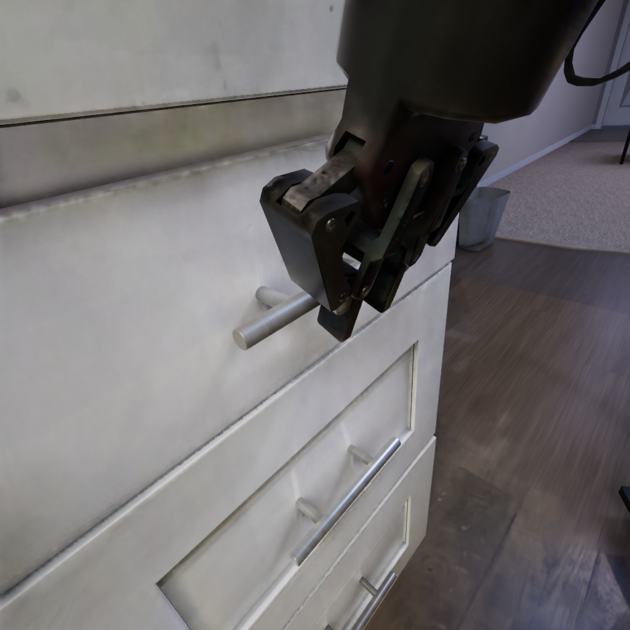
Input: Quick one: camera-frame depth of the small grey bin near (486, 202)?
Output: 190.9 centimetres
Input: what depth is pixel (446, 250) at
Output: 38.4 centimetres
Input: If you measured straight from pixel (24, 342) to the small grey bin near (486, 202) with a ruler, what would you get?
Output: 213.5 centimetres
